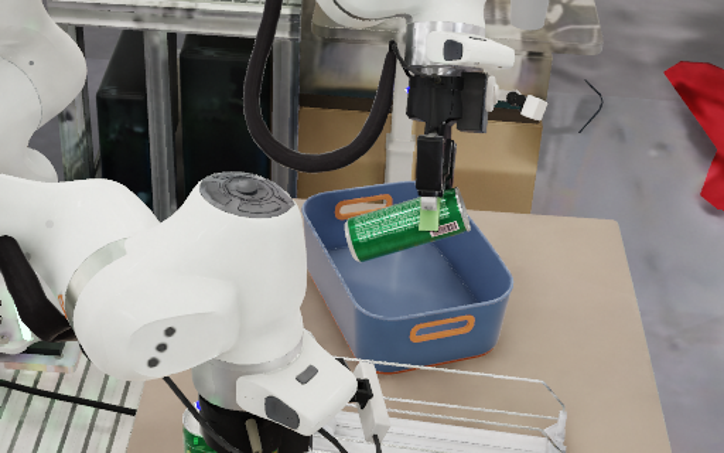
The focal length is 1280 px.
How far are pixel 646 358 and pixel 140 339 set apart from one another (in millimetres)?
843

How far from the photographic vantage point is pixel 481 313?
1492 mm

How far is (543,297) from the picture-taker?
64.92 inches

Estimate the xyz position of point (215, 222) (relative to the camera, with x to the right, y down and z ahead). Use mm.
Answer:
(-103, -2, 895)

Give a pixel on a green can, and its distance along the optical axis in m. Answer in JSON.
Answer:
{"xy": [364, 247], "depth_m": 1.410}

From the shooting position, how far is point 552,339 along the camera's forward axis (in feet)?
5.179

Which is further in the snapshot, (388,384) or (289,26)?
(289,26)

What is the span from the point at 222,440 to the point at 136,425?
471 millimetres

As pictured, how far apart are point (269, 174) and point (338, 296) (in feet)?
4.962

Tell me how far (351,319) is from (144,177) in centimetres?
161.8

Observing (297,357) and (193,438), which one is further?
(193,438)

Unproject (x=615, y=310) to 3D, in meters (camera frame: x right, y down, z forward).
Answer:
(0.325, 0.108, 1.633)

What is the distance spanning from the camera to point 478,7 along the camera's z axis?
4.570 feet

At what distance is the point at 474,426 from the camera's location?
4.721 feet

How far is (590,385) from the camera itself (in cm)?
150.8

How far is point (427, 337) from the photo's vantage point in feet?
4.870

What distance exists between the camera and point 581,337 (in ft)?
5.196

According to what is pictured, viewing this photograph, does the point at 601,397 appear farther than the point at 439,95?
Yes
